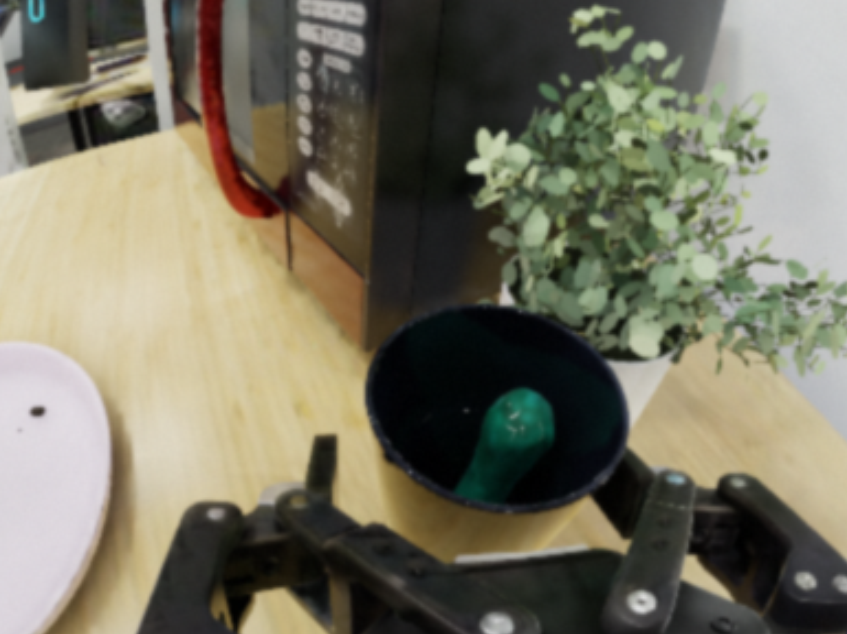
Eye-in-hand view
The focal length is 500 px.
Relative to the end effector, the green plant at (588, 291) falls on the right.
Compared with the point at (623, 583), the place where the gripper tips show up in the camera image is higher.
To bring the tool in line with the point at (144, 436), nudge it left.
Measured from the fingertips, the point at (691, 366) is 26 centimetres away.
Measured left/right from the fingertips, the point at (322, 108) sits 5 centimetres to the left.
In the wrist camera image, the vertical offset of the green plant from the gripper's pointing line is 5 centimetres up.
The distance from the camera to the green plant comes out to 17 centimetres.
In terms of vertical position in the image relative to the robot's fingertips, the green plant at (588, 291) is further up.
